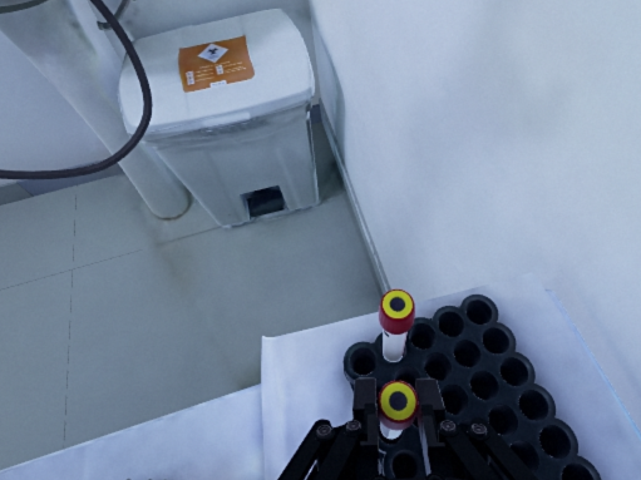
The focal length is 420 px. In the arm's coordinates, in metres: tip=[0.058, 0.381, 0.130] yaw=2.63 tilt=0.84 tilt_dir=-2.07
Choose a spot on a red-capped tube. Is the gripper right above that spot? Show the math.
Red-capped tube: pixel (399, 303)
Going straight down, the gripper lands at: (391, 408)
Error right in the picture ≈ 0.003 m
Error up in the picture ≈ 0.035 m
Picture right, in the arm's axes = (cos(yaw), sin(yaw)) = (cos(2.63), sin(2.63)) = (-0.872, 0.490)
Picture up, in the arm's axes = (-sin(yaw), cos(yaw)) = (-0.490, -0.872)
Move = error right × picture right + error up × picture up = 0.003 × (-0.872, 0.490) + 0.035 × (-0.490, -0.872) = (-0.020, -0.029) m
Target = tip + move = (0.058, 0.381) + (-0.020, -0.029) = (0.038, 0.352) m
Distance to move = √((-0.020)² + (-0.029)²) = 0.035 m
Lined up (within 0.02 m)? 0.035 ≥ 0.02, so no
